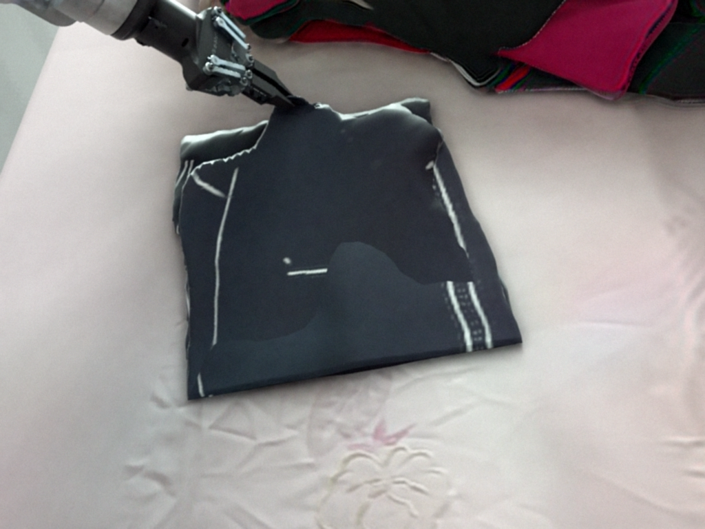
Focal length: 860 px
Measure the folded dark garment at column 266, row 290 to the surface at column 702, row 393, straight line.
38.3 cm.
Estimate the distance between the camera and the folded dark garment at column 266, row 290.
78.6 cm.
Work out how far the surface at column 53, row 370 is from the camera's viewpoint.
77.5 cm.
